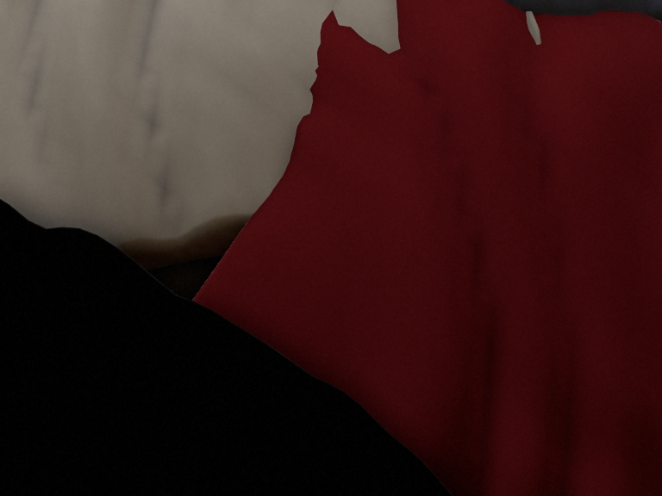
the surface at x=42, y=14 depth estimate = 16 inches
camera range to the surface at x=146, y=94 = 15 inches
the surface at x=219, y=319 depth (from camera) = 14 inches
the surface at x=502, y=55 camera range = 15 inches
